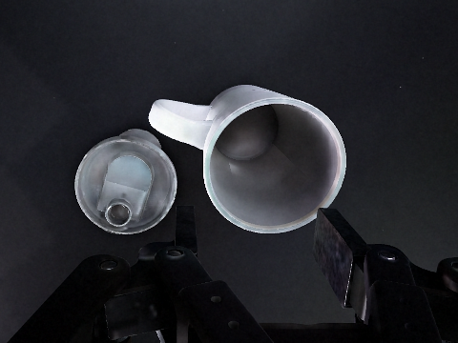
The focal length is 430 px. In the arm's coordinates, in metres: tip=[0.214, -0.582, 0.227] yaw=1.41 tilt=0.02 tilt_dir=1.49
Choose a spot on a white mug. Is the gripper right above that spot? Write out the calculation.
White mug: at (250, 131)
Spot straight below the gripper: (211, 122)
Offset right in the image ≈ 0.035 m
Offset up in the image ≈ -0.008 m
Image right, in the arm's axes = (cos(yaw), sin(yaw)) = (cos(1.41), sin(1.41)) = (0.160, 0.987)
Image up, in the arm's axes = (-sin(yaw), cos(yaw)) = (-0.987, 0.160)
Move = offset right × image right + offset up × image up = 0.035 × (0.160, 0.987) + (-0.008) × (-0.987, 0.160) = (0.013, 0.033) m
New position = tip + move = (0.214, -0.582) + (0.013, 0.033) = (0.227, -0.549) m
Distance to move = √(0.013² + 0.033²) = 0.035 m
Lined up (within 0.02 m)? 0.035 ≥ 0.02, so no
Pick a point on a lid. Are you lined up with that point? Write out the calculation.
Lid: at (109, 193)
Spot straight below the gripper: (211, 122)
Offset right in the image ≈ -0.088 m
Offset up in the image ≈ -0.065 m
Image right, in the arm's axes = (cos(yaw), sin(yaw)) = (cos(1.41), sin(1.41)) = (0.160, 0.987)
Image up, in the arm's axes = (-sin(yaw), cos(yaw)) = (-0.987, 0.160)
Move = offset right × image right + offset up × image up = -0.088 × (0.160, 0.987) + (-0.065) × (-0.987, 0.160) = (0.050, -0.097) m
New position = tip + move = (0.214, -0.582) + (0.050, -0.097) = (0.264, -0.679) m
Distance to move = √(0.050² + (-0.097)²) = 0.109 m
Lined up (within 0.02 m)? 0.109 ≥ 0.02, so no
